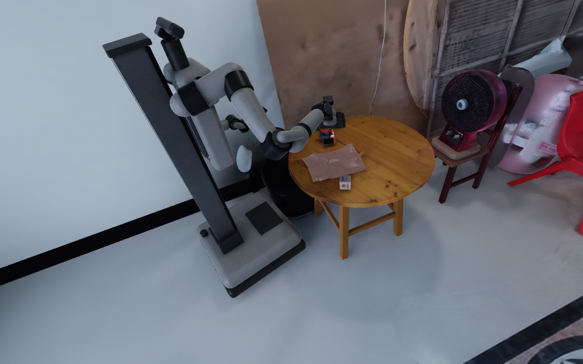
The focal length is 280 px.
Can you see whether the pink plastic sheet at (348, 154) or pixel (492, 230) is farther from the camera?
=> pixel (492, 230)
What's the range from the camera to the electric fan at (476, 107)?
=> about 132 cm
What's the camera's distance to pixel (294, 244)?
=> about 149 cm
Determine the distance from the electric fan at (476, 107) to pixel (535, 357).
=> about 109 cm
